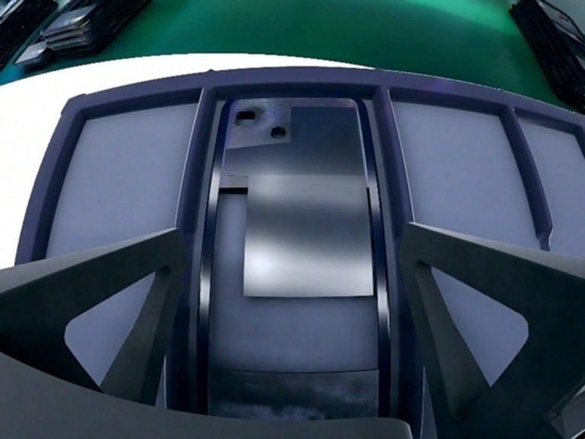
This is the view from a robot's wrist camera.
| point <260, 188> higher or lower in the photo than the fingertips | higher |
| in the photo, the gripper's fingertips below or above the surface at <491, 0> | below |
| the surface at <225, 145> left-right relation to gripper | left |
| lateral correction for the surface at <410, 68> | right |
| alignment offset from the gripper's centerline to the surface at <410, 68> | 8.0 cm right, then 6.5 cm up |
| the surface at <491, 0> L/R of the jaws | right |
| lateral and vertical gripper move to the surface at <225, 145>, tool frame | 2.9 cm left, then 2.4 cm up |
